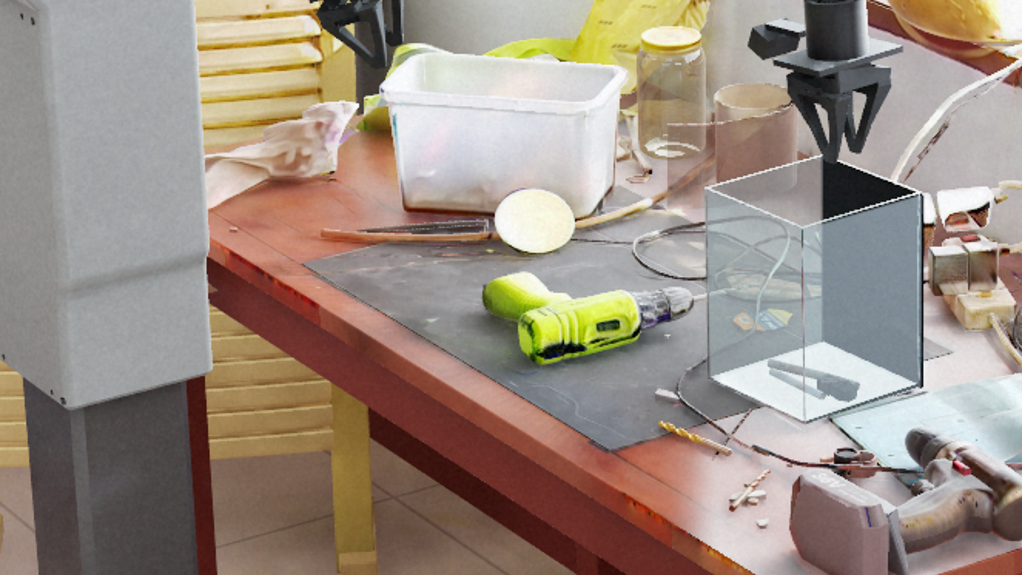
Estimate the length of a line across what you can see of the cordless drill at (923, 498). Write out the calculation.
Real size ≈ 20.4 cm
Edges: (794, 541), (1011, 470)
Size in the image = √((1011 − 794)² + (541 − 470)²) = 228 px
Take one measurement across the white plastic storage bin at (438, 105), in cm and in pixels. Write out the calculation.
Real size ≈ 24.5 cm
Edges: (391, 130), (616, 146)
Size in the image = √((616 − 391)² + (146 − 130)²) = 226 px
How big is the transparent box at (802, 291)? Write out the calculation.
Real size ≈ 20.7 cm
Edges: (706, 291), (922, 291)
Size in the image = 922 − 706 = 216 px
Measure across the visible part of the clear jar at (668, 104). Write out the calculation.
Real size ≈ 7.6 cm
Edges: (638, 104), (705, 104)
Size in the image = 705 − 638 = 67 px
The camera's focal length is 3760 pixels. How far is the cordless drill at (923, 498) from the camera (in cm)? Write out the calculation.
Depth = focal length × real size / size in the image = 3760 × 20.4 / 228 = 336.4 cm
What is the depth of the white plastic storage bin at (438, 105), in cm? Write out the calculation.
Depth = focal length × real size / size in the image = 3760 × 24.5 / 226 = 407.6 cm
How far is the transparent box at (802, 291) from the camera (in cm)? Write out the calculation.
Depth = focal length × real size / size in the image = 3760 × 20.7 / 216 = 360.3 cm
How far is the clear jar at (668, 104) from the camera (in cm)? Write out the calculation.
Depth = focal length × real size / size in the image = 3760 × 7.6 / 67 = 426.5 cm
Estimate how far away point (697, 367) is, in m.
3.692
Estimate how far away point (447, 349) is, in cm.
375.6
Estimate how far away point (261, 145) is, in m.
4.243
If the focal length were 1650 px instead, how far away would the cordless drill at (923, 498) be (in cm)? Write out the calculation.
Depth = focal length × real size / size in the image = 1650 × 20.4 / 228 = 147.6 cm
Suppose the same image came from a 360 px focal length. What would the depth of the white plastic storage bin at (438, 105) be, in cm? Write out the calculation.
Depth = focal length × real size / size in the image = 360 × 24.5 / 226 = 39.0 cm
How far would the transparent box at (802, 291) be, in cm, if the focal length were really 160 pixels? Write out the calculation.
Depth = focal length × real size / size in the image = 160 × 20.7 / 216 = 15.3 cm
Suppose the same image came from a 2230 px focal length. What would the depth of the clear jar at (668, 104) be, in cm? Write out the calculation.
Depth = focal length × real size / size in the image = 2230 × 7.6 / 67 = 253.0 cm
